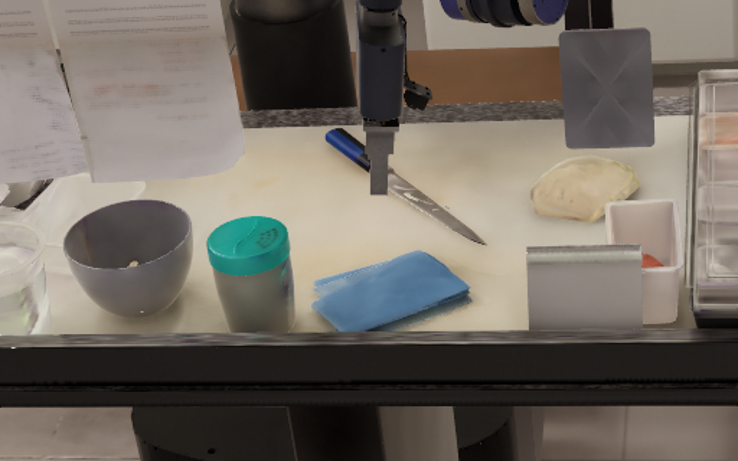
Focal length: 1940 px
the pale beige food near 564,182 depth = 2.21 m
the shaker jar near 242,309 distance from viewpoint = 2.03 m
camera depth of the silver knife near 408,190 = 2.29 m
